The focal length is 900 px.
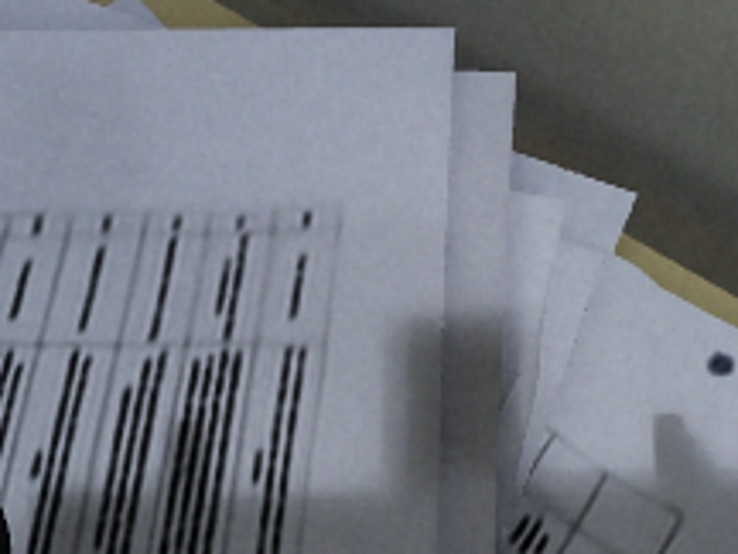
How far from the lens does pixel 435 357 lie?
0.198 metres

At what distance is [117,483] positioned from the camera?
19.4 cm

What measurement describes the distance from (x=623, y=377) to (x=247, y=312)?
90 mm

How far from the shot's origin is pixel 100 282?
219 mm

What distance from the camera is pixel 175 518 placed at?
0.619ft

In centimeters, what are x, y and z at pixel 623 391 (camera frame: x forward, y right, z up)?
(20.7, 6.1, -2.8)

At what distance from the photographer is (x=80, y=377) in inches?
8.17

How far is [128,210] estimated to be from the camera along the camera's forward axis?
0.228m

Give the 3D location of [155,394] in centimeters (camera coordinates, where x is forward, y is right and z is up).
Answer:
(20.3, -4.6, -2.7)

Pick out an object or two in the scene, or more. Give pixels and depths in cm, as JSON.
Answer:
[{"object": "printed sheet", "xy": [480, 217], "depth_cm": 21.8}]

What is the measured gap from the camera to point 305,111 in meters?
0.236

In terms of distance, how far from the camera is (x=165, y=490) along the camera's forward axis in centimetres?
19.2
